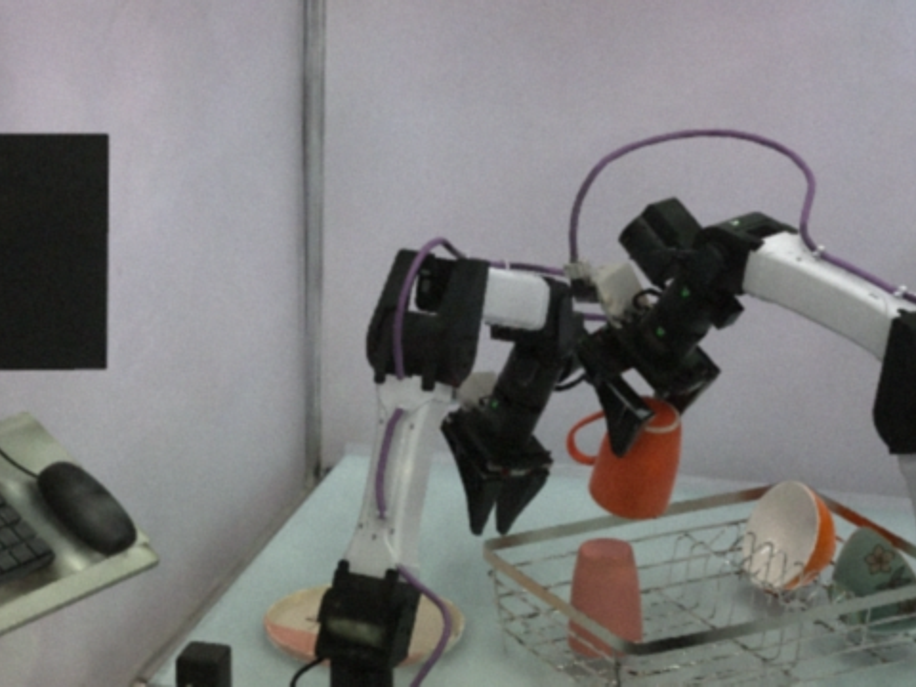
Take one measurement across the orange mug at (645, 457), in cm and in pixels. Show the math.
True span ≈ 10.0 cm
Endpoints: (590, 478), (681, 444)
Span in the image = sqrt((681 - 590)^2 + (478 - 444)^2) = 97 px
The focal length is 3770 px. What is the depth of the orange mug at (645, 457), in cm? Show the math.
Distance = focal length * true span / span in the image = 3770 * 10.0 / 97 = 388.7 cm
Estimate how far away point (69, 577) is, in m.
3.232
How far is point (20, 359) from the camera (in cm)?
323.5
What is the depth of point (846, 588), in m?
3.832
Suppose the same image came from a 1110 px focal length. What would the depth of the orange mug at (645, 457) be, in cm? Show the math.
Distance = focal length * true span / span in the image = 1110 * 10.0 / 97 = 114.4 cm
